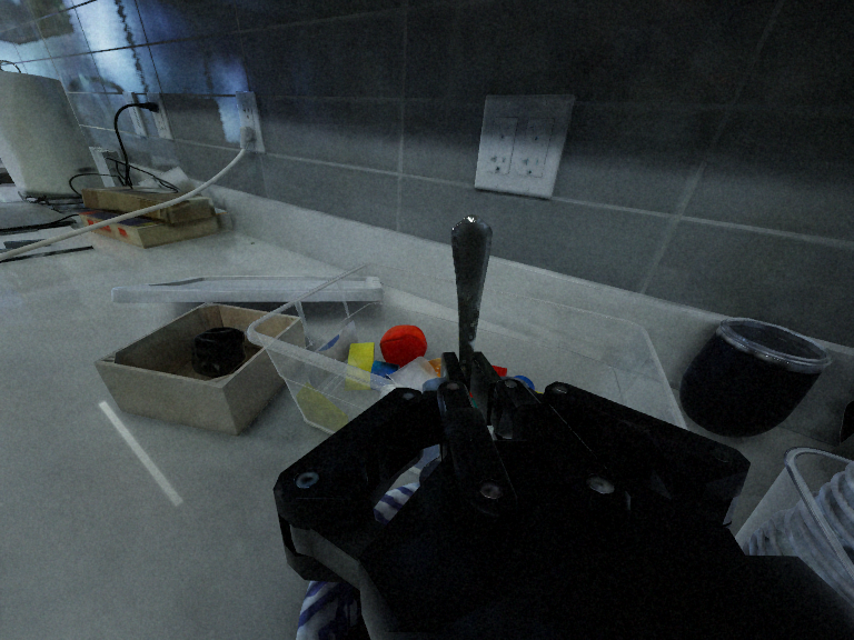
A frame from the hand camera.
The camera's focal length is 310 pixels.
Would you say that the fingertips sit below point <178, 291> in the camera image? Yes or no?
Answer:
yes
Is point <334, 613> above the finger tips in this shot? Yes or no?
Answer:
no
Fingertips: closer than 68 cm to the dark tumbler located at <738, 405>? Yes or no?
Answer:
yes
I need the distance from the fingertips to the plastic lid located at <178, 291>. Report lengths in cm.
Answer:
39.8 cm
